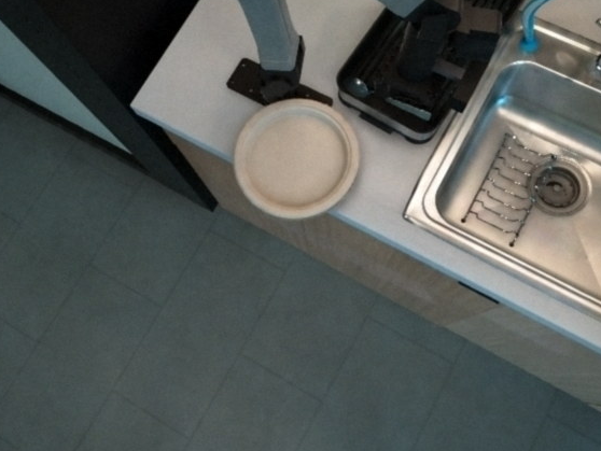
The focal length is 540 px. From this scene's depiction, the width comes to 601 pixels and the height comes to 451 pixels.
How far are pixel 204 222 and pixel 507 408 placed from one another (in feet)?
3.75

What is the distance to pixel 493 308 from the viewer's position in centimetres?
106.9

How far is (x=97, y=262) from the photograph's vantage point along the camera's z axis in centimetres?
185.3

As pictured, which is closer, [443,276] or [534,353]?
[443,276]

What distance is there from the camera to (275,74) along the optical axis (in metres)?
0.88

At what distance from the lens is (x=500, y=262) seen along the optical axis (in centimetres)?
90.4

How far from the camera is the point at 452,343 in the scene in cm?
170.9

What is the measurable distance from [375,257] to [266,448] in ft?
2.66

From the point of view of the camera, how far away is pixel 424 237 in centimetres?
93.0

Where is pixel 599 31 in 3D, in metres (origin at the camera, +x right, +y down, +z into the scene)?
(0.552, -0.358, 1.003)

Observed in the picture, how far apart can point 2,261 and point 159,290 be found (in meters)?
0.58

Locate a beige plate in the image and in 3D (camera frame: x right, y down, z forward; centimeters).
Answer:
(310, 139), at (1.8, -15.4, 96.7)

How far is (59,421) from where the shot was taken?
5.674 feet

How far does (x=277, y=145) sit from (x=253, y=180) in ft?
0.25

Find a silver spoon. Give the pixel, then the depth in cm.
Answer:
(355, 88), 93.3 cm

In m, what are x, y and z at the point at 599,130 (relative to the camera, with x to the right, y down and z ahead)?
(0.582, -0.185, 1.056)

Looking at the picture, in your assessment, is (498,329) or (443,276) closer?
(443,276)

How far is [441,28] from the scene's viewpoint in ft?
2.27

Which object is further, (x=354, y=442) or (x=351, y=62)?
(x=354, y=442)
